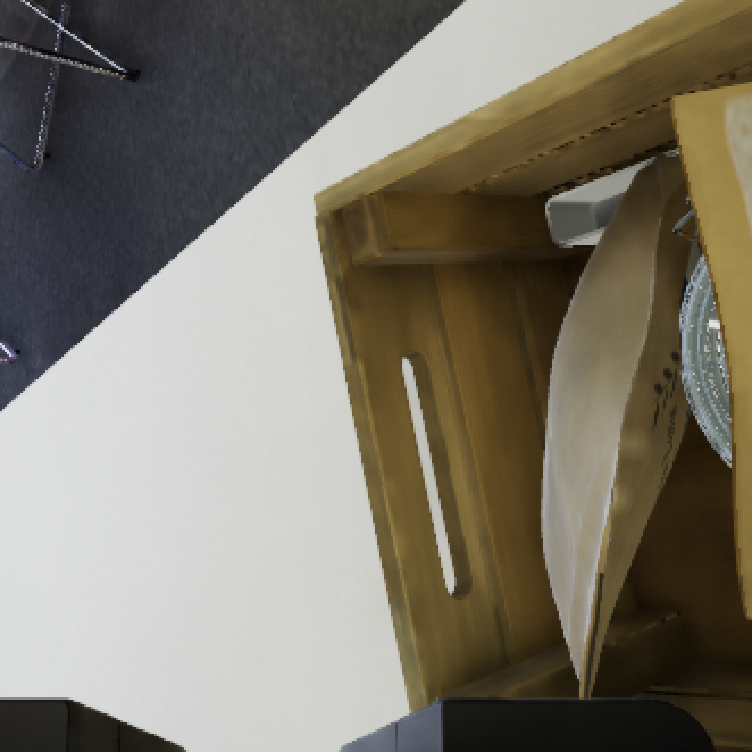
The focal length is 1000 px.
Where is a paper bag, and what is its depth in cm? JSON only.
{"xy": [630, 450], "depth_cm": 28.3}
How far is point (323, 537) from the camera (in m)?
0.599
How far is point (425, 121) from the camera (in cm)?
51.4
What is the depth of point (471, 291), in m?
0.407
